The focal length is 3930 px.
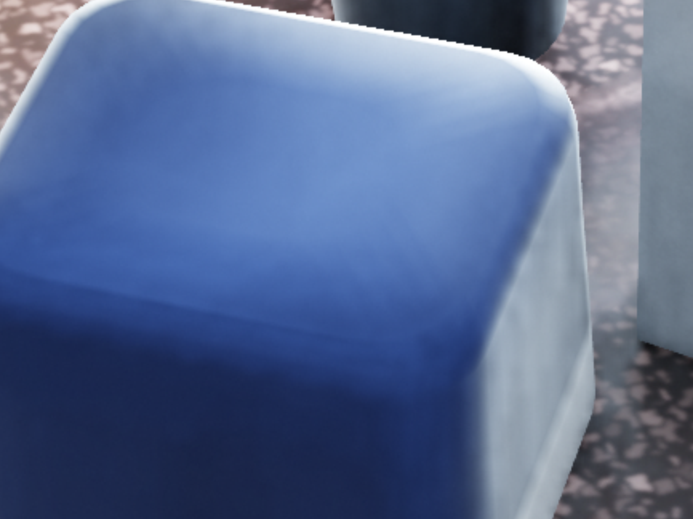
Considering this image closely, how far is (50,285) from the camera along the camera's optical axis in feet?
7.119

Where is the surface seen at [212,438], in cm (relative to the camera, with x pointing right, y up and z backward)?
(-7.5, -9.9, -219.0)

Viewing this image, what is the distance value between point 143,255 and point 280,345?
0.333 ft

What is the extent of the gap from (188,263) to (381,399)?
0.450ft

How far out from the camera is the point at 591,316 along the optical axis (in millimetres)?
2499

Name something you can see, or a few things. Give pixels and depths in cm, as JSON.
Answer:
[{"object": "blue pouffe", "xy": [357, 234], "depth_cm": 218.4}]

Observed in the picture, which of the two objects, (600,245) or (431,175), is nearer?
(431,175)

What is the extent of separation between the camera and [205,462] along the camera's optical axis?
7.231 feet

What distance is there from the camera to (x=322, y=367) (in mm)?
2130

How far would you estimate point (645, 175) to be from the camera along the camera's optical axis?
7.816 feet

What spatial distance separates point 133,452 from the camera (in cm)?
221.7

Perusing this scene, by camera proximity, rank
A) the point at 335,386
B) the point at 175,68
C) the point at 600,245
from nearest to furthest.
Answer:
the point at 335,386, the point at 175,68, the point at 600,245

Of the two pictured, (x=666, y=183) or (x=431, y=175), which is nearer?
(x=431, y=175)

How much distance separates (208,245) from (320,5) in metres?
0.576

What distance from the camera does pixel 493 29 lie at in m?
2.630

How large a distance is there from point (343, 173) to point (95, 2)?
223 mm

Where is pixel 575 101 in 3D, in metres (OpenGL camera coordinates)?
(0.154, 0.106, -2.648)

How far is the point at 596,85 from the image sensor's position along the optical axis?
2659 millimetres
